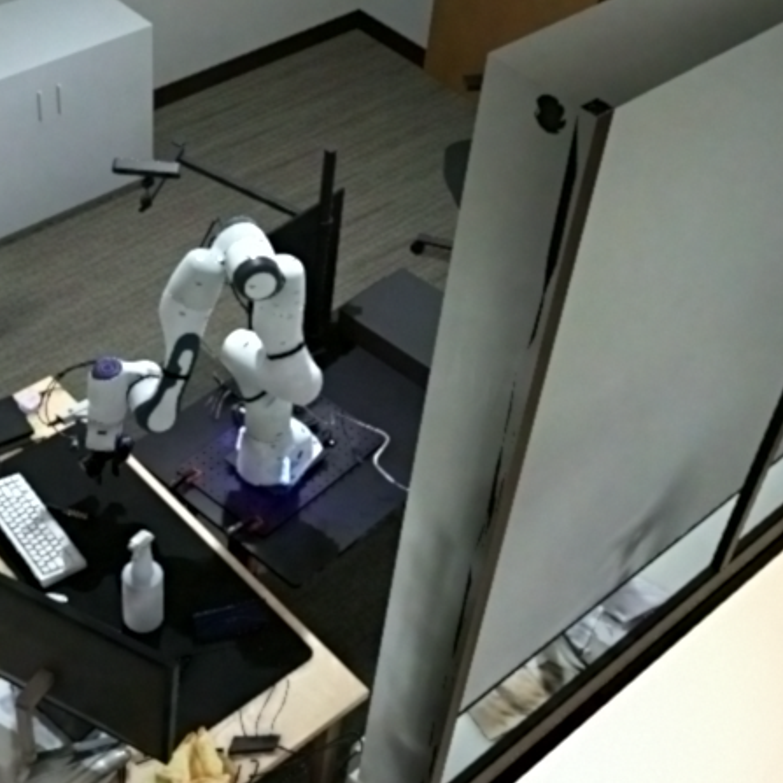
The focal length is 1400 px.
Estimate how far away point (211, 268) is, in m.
2.961
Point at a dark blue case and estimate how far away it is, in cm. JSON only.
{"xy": [223, 617], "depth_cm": 307.0}
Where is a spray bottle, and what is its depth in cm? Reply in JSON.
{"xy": [141, 592], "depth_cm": 297.6}
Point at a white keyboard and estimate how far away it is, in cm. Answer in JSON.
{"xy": [11, 514], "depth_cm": 324.9}
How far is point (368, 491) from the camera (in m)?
3.470
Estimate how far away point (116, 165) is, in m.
3.517
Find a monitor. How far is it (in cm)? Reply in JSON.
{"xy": [46, 647], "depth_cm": 263.7}
